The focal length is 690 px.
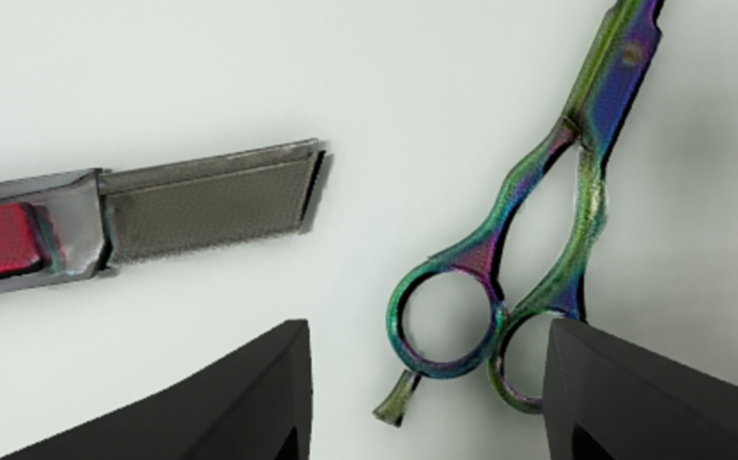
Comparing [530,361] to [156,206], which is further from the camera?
[530,361]

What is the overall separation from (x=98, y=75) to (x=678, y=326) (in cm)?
15.6

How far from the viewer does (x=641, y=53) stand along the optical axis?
16.6 cm

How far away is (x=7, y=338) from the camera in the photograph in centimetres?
15.5

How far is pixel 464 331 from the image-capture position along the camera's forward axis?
0.564 ft

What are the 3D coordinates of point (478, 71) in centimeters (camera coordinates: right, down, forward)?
(2.7, -3.8, 16.7)

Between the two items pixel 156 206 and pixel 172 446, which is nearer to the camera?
pixel 172 446

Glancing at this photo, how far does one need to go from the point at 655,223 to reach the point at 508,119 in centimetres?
4.9

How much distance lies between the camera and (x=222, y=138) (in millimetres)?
158

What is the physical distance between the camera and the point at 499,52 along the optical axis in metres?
0.17

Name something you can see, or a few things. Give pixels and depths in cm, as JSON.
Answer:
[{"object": "iridescent scissors", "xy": [606, 84], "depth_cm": 16.6}]

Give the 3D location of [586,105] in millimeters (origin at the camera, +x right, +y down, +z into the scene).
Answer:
(53, -30, 166)

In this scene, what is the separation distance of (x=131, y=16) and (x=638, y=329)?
145mm

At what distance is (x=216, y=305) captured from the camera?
0.16 metres

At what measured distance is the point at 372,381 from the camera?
0.17 metres

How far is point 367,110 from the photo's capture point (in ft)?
0.54

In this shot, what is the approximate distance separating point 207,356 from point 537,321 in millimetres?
82
